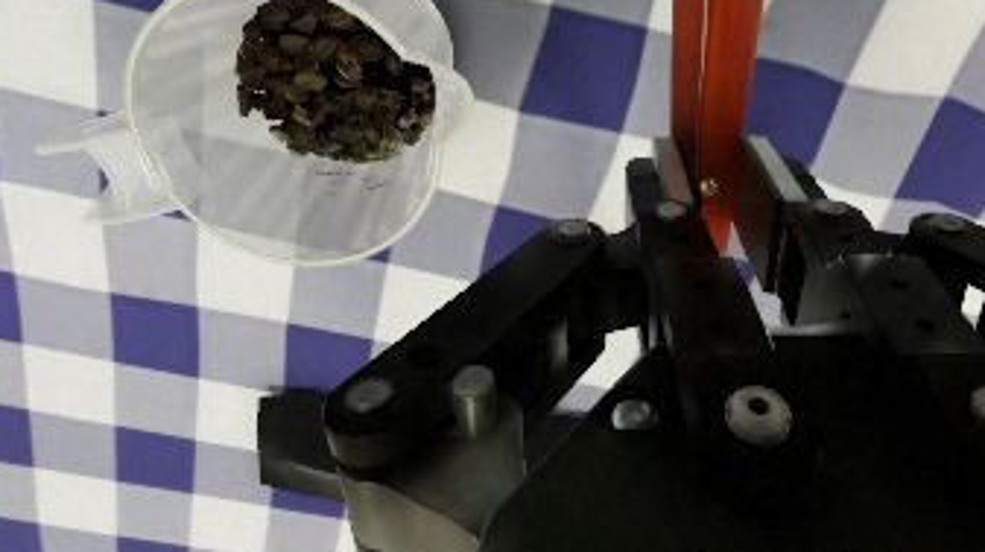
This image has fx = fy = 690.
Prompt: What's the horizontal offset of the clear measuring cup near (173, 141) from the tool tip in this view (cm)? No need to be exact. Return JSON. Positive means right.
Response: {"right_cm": -15}

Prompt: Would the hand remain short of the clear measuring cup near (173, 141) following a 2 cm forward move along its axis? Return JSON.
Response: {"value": true}

